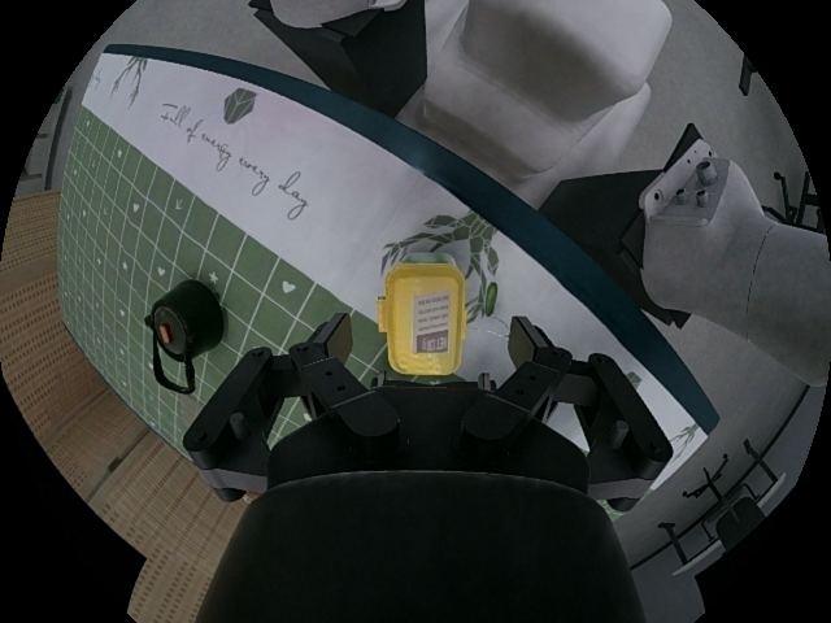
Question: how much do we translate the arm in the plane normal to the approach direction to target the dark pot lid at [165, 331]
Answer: Left: 0.281m, then down: 0.039m.

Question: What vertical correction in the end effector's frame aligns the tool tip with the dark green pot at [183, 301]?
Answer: Down: 0.013m.

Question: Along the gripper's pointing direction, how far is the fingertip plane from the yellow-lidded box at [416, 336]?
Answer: 0.045m.

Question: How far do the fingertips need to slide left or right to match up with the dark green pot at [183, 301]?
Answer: Left: 0.261m.

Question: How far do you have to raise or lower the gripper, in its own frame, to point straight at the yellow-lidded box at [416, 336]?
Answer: Down: 0.029m.

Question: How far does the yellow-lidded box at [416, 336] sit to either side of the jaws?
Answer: Left: 0.010m.

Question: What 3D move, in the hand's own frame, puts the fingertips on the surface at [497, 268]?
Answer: Right: 0.063m, then up: 0.007m, then forward: 0.118m.

